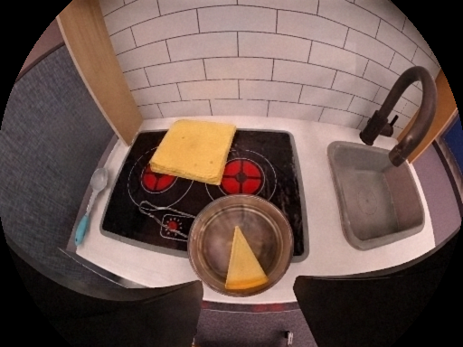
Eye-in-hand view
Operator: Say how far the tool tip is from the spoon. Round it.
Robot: 0.27 meters
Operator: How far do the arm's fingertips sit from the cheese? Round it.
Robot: 0.04 meters
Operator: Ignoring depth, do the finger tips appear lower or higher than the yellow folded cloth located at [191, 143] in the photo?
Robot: lower
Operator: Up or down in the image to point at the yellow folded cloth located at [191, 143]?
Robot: up
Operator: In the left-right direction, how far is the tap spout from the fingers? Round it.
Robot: right by 0.18 meters
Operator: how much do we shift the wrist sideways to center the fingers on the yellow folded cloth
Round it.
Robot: left by 0.07 meters
